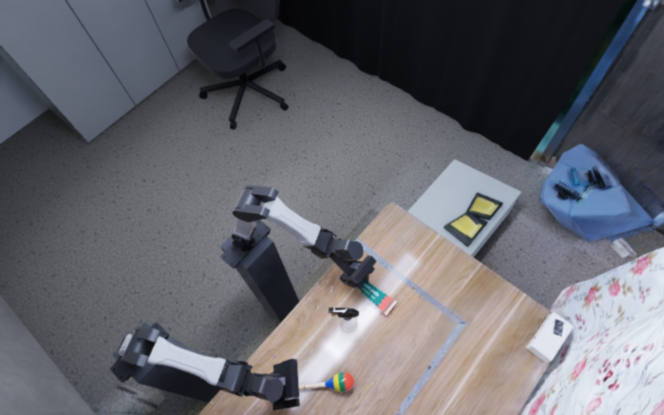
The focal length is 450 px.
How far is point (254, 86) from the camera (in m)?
3.032
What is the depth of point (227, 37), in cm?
274.9
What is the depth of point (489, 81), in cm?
247.1
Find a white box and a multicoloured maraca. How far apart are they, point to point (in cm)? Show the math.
White box: at (544, 347), depth ≈ 139.0 cm
Multicoloured maraca: at (337, 379), depth ≈ 137.5 cm
Offset in the image plane ≈ 64.5 cm
Depth offset = 139.0 − 137.5 = 1.5 cm
Distance = √(offset in the image plane² + depth offset²) = √(64.5² + 1.5²) = 64.5 cm
